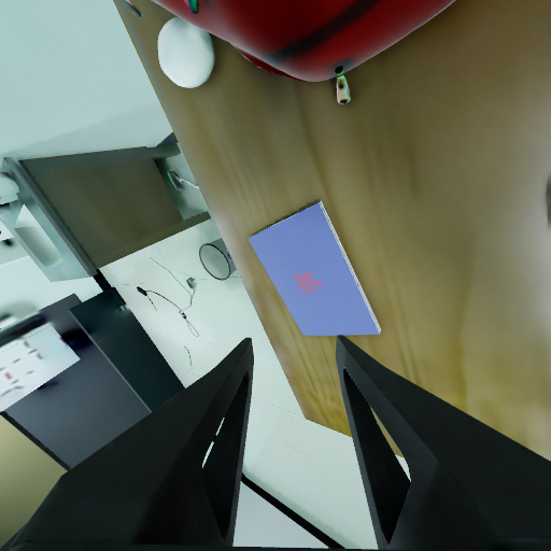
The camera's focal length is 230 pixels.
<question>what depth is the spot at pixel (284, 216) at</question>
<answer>~33.6 centimeters.</answer>
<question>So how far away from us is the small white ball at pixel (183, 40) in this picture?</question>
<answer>~24.3 centimeters.</answer>
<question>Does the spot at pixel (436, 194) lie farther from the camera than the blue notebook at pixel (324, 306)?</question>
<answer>No.</answer>
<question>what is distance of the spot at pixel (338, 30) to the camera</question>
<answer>~14.6 centimeters.</answer>
